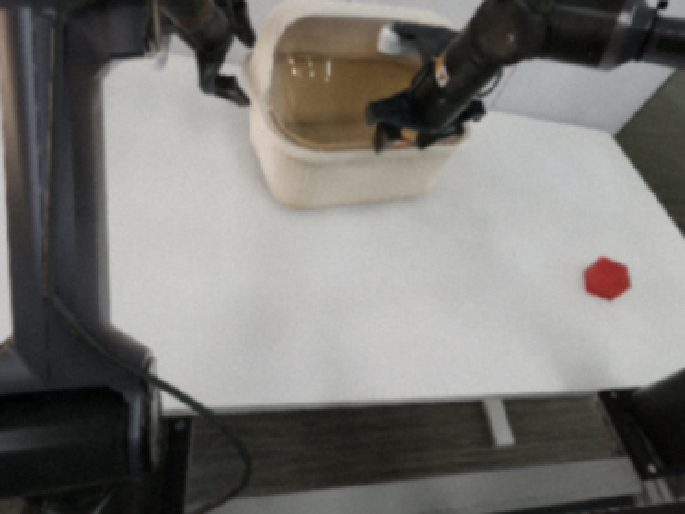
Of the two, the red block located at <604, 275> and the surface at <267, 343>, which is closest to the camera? surface at <267, 343>
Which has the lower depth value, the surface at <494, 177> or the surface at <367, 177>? surface at <367, 177>
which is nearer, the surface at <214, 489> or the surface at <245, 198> surface at <245, 198>
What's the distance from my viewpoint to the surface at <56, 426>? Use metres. 0.229
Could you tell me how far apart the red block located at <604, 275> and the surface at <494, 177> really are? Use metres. 0.292
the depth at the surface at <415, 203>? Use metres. 0.738
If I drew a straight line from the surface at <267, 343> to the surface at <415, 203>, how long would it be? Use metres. 0.376
